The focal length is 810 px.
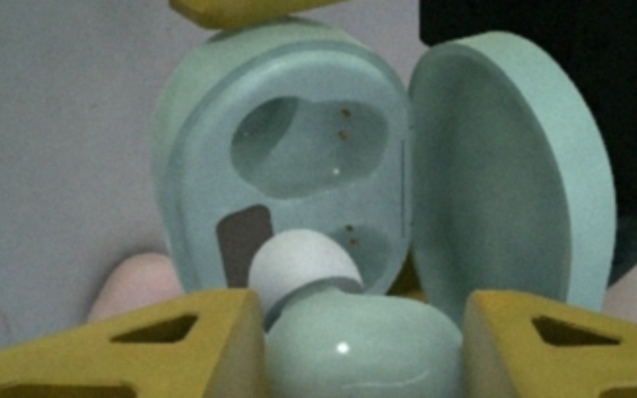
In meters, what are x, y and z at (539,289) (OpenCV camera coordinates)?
(0.035, 0.014, 0.127)

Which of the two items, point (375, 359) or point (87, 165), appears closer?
point (375, 359)

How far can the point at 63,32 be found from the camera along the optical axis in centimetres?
32.7

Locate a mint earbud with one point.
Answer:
(367,357)

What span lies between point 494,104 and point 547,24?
60mm

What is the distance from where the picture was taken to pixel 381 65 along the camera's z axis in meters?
0.117

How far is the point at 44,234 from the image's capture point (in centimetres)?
36.4

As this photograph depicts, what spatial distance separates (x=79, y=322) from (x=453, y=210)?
29.9cm

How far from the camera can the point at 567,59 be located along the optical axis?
0.172 m

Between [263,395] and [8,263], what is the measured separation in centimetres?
31.0

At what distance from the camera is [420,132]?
0.429 ft

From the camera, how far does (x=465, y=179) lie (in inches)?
5.33

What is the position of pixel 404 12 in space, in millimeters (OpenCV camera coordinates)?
(45, -96, 424)

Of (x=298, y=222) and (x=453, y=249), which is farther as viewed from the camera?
(x=453, y=249)

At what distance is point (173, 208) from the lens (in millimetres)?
114

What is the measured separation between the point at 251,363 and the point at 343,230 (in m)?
0.069

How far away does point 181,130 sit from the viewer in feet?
0.354

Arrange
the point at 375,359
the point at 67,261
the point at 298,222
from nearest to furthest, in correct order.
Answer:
the point at 375,359 < the point at 298,222 < the point at 67,261
